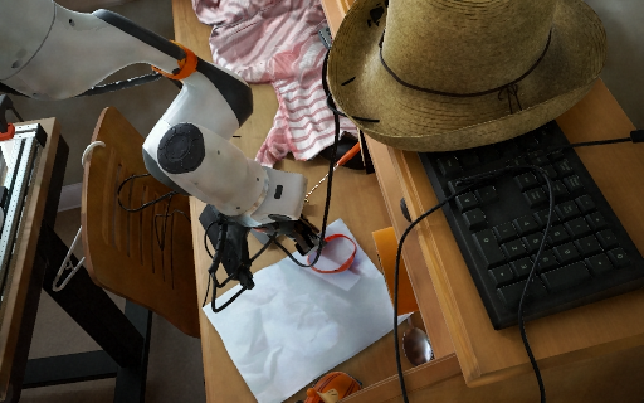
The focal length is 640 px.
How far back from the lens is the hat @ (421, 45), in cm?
roughly 59.9 cm
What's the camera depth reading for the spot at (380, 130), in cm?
roughly 66.9 cm
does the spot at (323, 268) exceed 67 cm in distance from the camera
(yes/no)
yes
